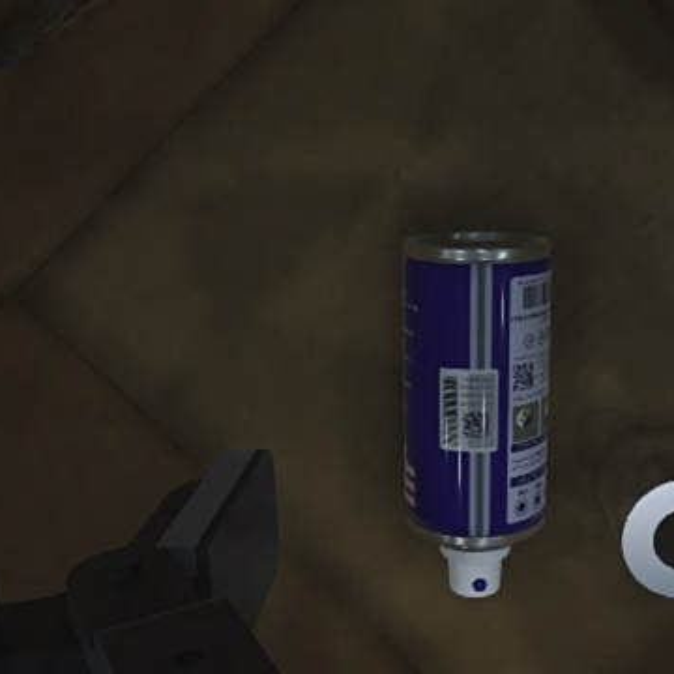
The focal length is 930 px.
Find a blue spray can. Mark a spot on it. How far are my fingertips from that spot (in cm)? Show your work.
Where the fingertips would meet: pixel (488, 499), depth ≈ 15.4 cm
Blue spray can: pixel (482, 498), depth ≈ 27.5 cm
Forward = object depth − fingertip depth = 27.5 − 15.4 = 12.1 cm
Right of the fingertips ≈ 0.1 cm
Down from the fingertips ≈ 2.1 cm
Distance = √(forward² + right² + down²) = √(12.1² + 0.1² + 2.1²) = 12.3 cm
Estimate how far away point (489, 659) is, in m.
0.34
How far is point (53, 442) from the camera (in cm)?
26.2
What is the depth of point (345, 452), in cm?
31.9
